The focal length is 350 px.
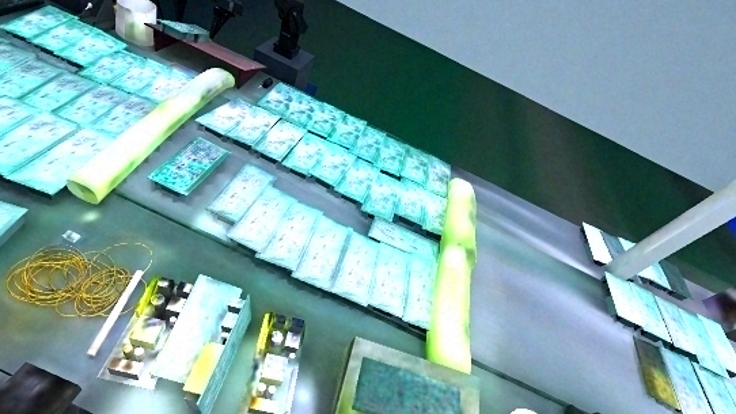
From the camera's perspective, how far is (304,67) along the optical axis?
1.09 metres

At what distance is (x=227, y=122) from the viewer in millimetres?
715

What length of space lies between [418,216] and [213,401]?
50.7 cm

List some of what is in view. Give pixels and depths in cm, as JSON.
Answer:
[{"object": "green circuit board", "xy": [203, 34], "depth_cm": 84.1}]

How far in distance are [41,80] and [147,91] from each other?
0.17m

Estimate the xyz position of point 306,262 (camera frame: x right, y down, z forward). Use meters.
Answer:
(-0.105, 0.094, 0.546)

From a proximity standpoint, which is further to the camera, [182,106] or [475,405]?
[182,106]

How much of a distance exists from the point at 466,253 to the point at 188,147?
1.807ft

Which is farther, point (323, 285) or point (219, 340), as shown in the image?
point (323, 285)

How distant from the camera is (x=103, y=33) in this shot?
76.3 cm

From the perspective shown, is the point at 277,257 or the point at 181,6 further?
the point at 181,6

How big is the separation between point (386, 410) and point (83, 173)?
0.54 metres

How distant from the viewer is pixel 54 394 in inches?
12.24

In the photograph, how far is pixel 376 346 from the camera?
17.82 inches

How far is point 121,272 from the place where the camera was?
435 millimetres

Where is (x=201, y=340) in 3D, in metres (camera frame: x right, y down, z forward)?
(-0.208, 0.166, 0.396)

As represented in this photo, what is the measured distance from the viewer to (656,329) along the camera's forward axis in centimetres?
78.3

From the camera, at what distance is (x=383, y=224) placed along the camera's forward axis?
0.69 meters
